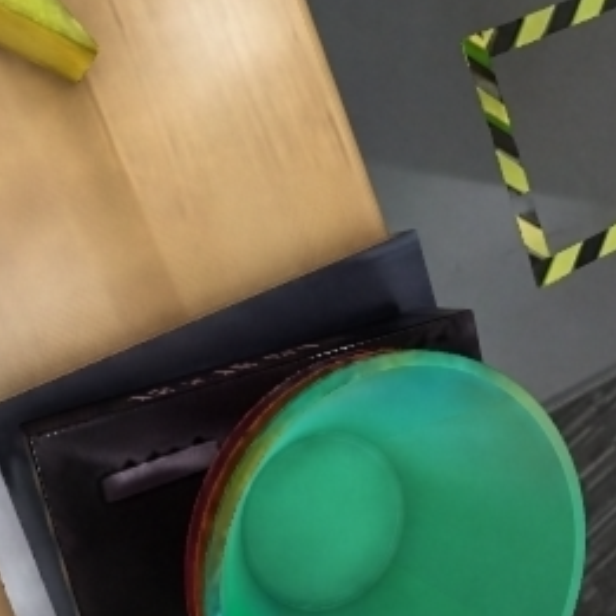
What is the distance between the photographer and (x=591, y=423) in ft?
5.842

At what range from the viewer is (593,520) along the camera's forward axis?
1793 mm

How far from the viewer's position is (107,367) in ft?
0.939

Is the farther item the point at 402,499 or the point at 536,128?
the point at 536,128

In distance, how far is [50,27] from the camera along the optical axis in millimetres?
257

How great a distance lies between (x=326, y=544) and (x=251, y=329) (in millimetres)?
86

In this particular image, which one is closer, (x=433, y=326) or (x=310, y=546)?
(x=310, y=546)

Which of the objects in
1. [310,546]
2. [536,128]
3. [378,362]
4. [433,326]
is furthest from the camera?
[536,128]

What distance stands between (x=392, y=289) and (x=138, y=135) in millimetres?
117

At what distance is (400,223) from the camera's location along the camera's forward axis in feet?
5.124

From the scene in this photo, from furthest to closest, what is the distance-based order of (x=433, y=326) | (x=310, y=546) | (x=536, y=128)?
(x=536, y=128) → (x=433, y=326) → (x=310, y=546)

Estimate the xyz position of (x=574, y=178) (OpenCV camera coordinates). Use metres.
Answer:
(0.528, -0.254, 1.740)

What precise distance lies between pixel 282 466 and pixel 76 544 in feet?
0.237

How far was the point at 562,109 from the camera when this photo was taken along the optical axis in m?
1.721

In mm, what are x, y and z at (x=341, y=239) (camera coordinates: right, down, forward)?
(13, -28, 348)

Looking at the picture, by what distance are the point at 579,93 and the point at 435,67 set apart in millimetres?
338

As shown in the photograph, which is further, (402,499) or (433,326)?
(433,326)

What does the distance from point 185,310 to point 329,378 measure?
120 millimetres

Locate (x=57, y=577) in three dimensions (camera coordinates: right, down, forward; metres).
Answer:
(-0.090, 0.097, 0.278)

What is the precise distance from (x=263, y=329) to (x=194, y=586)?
125 millimetres

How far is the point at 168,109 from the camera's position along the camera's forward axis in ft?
1.035

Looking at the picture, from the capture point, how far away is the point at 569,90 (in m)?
1.727

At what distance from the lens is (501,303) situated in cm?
166.9
